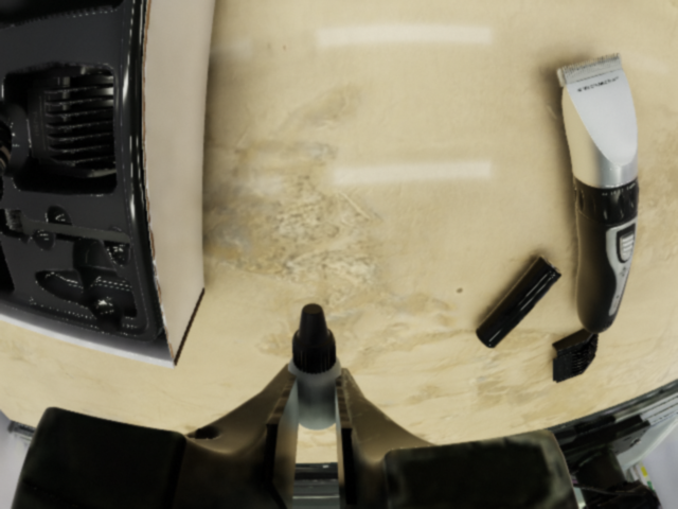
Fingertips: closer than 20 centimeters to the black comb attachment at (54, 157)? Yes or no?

yes

